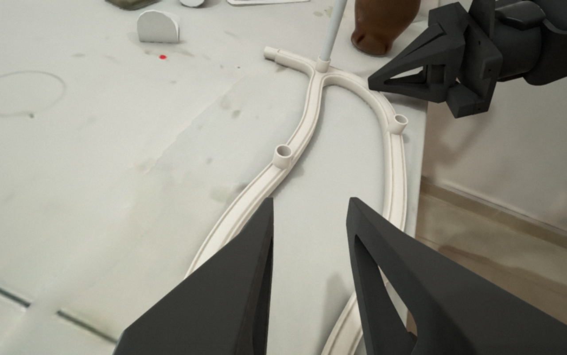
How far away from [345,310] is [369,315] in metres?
0.095

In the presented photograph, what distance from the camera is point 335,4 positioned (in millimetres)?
286

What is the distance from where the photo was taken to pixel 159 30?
0.335m

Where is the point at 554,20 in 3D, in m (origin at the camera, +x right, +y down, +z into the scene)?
(0.240, -0.138, 0.272)

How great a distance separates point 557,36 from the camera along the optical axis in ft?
0.841

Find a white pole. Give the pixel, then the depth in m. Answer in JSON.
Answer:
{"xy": [325, 57], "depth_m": 0.324}

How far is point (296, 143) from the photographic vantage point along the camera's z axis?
0.864ft

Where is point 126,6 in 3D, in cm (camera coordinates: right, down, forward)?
(-19.1, -20.6, 37.3)

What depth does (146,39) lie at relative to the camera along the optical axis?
34.0 cm

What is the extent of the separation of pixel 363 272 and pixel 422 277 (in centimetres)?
4.3

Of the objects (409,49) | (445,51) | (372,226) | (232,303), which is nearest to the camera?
(232,303)

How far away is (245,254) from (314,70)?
30.2 cm

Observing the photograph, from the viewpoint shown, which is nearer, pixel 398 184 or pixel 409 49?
pixel 398 184

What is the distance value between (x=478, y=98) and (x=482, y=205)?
106.6 cm

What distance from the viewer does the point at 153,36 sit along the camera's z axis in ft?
1.113

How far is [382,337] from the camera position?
0.311 ft

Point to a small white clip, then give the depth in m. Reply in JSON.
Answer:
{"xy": [158, 29], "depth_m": 0.334}

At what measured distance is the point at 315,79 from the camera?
0.327 m

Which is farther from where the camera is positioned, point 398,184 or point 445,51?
point 445,51
